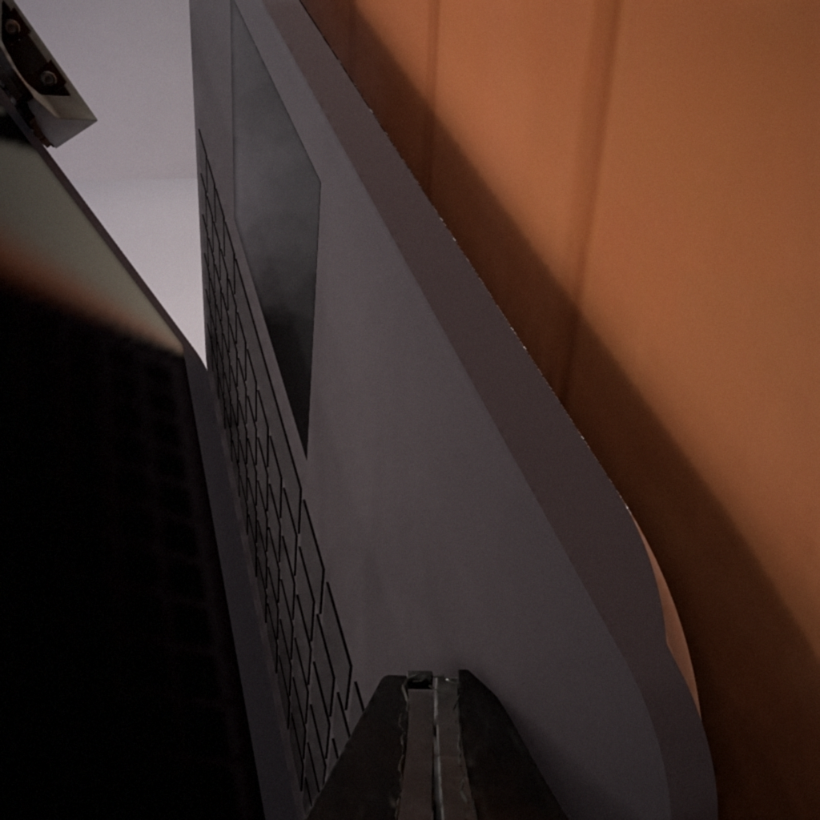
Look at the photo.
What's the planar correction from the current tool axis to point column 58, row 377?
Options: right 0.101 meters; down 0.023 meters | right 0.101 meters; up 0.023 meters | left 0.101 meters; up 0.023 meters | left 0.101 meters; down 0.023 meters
left 0.101 meters; down 0.023 meters

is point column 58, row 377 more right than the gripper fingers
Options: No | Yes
No

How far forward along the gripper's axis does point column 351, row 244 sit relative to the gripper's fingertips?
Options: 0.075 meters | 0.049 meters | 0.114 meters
0.049 meters

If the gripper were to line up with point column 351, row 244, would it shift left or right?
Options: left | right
left

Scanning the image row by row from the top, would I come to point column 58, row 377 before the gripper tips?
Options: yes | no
yes

